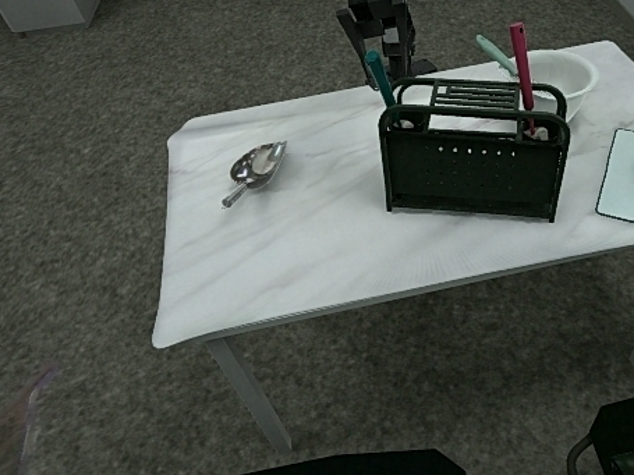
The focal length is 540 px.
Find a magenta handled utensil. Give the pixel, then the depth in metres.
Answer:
(523, 70), 0.906 metres

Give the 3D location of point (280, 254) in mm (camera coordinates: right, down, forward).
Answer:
(-69, 35, 1126)

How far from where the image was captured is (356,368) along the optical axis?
1700mm

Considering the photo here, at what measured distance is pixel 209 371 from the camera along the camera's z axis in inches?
71.04

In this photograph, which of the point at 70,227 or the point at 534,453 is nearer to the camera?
the point at 534,453

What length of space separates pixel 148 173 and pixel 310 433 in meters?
1.499

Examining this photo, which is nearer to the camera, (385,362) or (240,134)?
(240,134)

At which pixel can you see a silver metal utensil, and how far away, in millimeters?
[257, 172], 1312 millimeters

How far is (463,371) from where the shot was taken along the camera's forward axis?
1615 mm

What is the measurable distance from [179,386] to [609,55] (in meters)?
1.629

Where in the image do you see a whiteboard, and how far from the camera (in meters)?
(629, 201), 1.035 meters

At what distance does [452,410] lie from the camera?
5.053 feet

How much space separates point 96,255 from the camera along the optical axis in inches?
89.37

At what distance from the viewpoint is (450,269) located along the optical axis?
101.5cm

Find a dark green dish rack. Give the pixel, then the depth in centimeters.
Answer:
[539,181], 98.7 centimeters

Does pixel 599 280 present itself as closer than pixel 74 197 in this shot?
Yes

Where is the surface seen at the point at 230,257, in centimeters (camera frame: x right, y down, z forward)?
(-17.2, 4.1, 114.7)

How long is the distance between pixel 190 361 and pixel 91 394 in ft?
1.032

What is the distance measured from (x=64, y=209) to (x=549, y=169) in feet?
7.048

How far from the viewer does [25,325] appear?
6.861 feet

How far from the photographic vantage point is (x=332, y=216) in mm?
1172
